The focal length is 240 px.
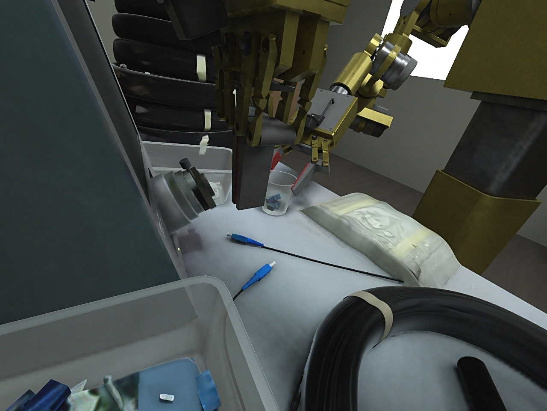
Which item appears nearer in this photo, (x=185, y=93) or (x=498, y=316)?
(x=498, y=316)

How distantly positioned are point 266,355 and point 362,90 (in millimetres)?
593

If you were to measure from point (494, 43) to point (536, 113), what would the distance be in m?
0.159

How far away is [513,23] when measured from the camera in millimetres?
407

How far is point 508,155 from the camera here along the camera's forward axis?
0.418 m

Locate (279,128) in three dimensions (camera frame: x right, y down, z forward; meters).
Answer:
(0.004, -0.045, 0.140)

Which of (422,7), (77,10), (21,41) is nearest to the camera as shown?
(21,41)

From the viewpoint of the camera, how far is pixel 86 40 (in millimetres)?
151

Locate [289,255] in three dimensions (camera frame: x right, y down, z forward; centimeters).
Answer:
(2.3, 7.1, 33.8)

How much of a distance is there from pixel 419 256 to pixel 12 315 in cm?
41.5

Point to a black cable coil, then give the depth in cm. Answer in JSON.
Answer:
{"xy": [395, 309], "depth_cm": 23.0}

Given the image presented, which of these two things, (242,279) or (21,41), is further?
(242,279)

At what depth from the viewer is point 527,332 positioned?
229 mm

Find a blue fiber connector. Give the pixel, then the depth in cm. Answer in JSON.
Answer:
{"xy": [266, 270], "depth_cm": 29.2}

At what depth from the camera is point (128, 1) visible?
16.11 inches

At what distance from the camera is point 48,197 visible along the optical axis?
12.0 cm

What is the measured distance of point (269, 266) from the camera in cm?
29.7

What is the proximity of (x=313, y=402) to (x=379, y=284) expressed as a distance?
19.7cm

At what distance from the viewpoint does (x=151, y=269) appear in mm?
171

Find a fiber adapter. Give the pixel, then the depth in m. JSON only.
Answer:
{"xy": [202, 381], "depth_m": 0.179}
